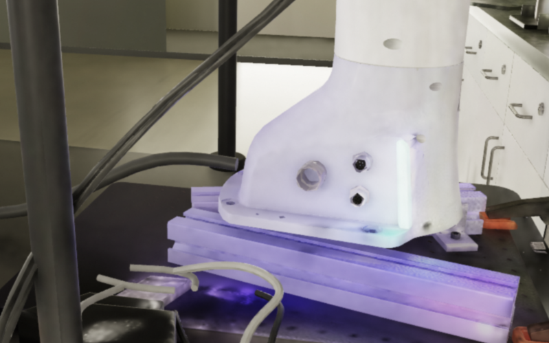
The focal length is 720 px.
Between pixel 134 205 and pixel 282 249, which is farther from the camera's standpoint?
pixel 134 205

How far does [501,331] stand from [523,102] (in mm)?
1015

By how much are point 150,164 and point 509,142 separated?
107.8 centimetres

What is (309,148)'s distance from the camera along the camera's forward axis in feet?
1.968

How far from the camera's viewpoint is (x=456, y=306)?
1.864 ft

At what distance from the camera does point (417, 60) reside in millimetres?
568

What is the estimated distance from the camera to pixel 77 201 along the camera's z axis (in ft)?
1.398

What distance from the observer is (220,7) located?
899mm

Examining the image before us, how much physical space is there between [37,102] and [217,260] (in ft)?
0.944

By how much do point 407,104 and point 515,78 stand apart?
3.518ft

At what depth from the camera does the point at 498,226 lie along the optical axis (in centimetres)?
78.0

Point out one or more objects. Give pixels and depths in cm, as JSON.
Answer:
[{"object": "cable", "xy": [269, 278], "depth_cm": 48.8}, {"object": "kitchen drawer", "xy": [493, 53], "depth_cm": 184.5}]

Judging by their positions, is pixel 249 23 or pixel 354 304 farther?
pixel 354 304

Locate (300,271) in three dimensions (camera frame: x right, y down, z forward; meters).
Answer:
(0.023, 0.086, 0.619)

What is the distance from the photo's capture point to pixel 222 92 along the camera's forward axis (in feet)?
3.058

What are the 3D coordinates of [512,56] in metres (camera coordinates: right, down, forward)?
(0.532, -0.256, 1.608)

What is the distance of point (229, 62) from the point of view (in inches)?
36.16

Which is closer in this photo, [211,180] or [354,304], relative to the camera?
[354,304]
